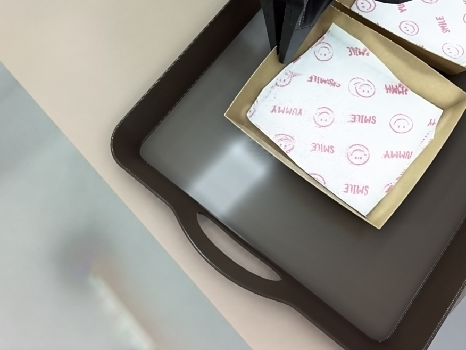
width of the white printed liner at (x=352, y=126) ... 12.9 cm
the white printed liner at (x=352, y=126) depth value ... 34.9 cm
